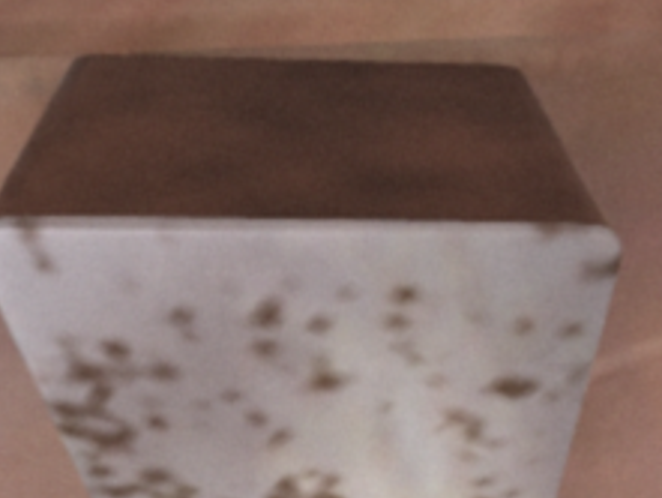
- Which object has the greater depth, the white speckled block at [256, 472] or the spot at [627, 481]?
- the spot at [627, 481]
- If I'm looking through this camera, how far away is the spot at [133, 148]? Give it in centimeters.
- 7 centimeters
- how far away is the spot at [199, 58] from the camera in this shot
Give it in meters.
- 0.09 meters
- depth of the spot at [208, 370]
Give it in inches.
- 3 inches
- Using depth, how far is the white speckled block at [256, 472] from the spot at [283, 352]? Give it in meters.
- 0.02 meters
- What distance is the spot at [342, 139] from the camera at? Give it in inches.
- 3 inches
